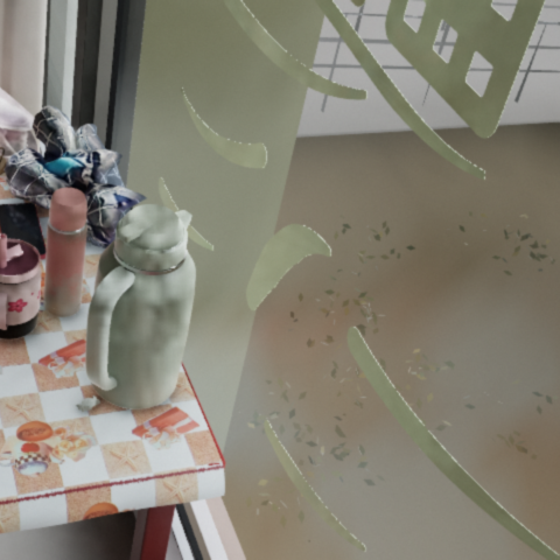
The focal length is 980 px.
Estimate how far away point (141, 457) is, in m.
1.472
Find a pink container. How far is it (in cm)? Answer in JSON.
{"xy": [16, 309], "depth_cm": 157.9}
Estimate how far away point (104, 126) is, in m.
2.043
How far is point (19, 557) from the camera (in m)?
1.944
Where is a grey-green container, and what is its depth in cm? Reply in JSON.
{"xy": [140, 370], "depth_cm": 148.2}
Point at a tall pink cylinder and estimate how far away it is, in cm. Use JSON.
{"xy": [69, 273], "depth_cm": 162.5}
